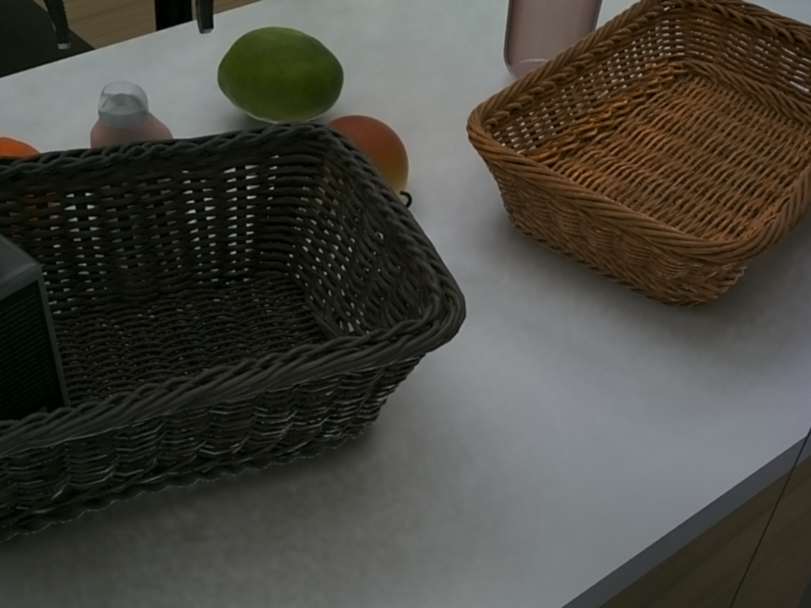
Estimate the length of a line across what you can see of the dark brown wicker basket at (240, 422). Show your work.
Actual span ≈ 18.0 cm
Edge pixels: (93, 147), (173, 486)
Span in pixels = √((173 − 93)² + (486 − 147)²) = 348 px
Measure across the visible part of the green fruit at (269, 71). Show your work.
Actual span ≈ 8.2 cm
Edge pixels: (224, 56), (339, 95)
Span in pixels = √((339 − 224)² + (95 − 56)²) = 121 px
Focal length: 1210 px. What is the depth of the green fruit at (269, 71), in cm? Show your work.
Distance = focal length × actual span ÷ span in pixels = 1210 × 8.2 ÷ 121 = 82.0 cm
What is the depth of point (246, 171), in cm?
65.9
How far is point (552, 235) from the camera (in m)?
0.74
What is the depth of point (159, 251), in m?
0.66
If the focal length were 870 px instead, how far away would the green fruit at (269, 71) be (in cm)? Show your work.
Distance = focal length × actual span ÷ span in pixels = 870 × 8.2 ÷ 121 = 59.0 cm
